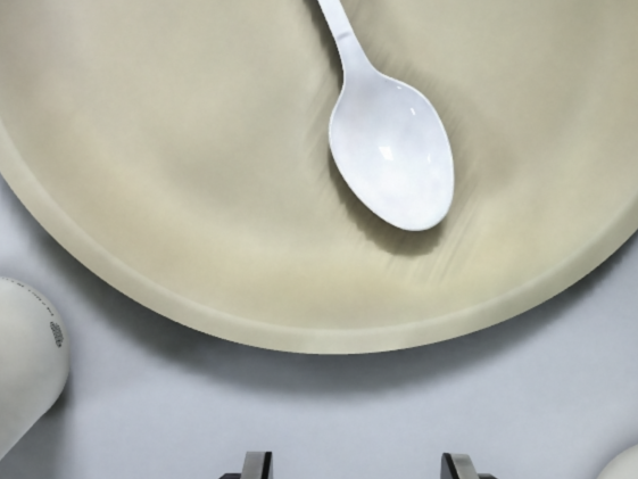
the surface at column 514, row 226 camera distance ... 9.4 inches.
distance camera to the white plastic spoon near column 399, row 160 ... 9.5 inches.
the surface at column 576, row 158 camera range ... 9.6 inches.
the surface at column 467, row 294 range from camera ... 9.0 inches.
the white plastic spoon near column 399, row 160 → the surface at column 596, row 462 length ... 4.9 inches.
point-to-point distance the surface at column 576, row 158–the surface at column 547, row 270 ... 1.7 inches.
